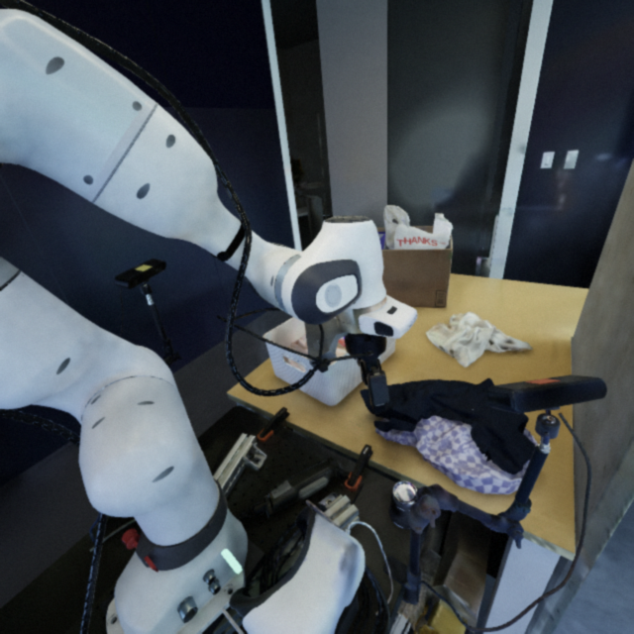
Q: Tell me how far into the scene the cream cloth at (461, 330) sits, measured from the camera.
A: 45.4 in
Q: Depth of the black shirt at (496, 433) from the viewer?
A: 27.2 in
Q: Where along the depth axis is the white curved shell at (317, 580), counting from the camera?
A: 17.0 in
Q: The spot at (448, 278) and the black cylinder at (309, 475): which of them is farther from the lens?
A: The spot at (448, 278)
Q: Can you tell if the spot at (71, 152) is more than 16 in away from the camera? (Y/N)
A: N
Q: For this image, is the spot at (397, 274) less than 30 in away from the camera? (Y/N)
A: N
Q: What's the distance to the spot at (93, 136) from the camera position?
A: 9.6 in
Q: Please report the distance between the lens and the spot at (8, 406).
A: 11.5 in
